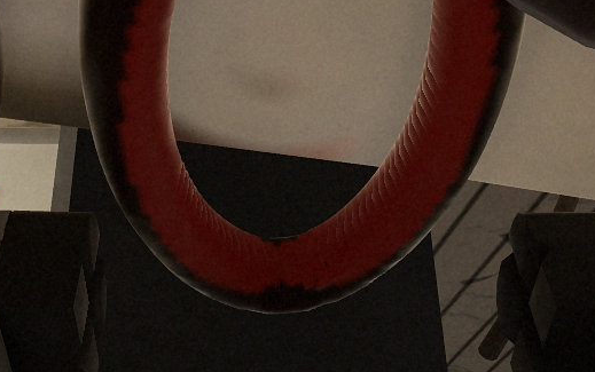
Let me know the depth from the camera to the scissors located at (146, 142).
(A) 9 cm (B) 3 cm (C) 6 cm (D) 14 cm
(A) 9 cm
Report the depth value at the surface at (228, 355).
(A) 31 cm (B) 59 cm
(A) 31 cm
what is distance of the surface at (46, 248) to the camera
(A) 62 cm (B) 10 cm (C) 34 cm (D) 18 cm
(B) 10 cm
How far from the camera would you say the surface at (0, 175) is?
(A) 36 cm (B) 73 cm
(B) 73 cm
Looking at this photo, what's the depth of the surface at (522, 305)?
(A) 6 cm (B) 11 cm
(B) 11 cm
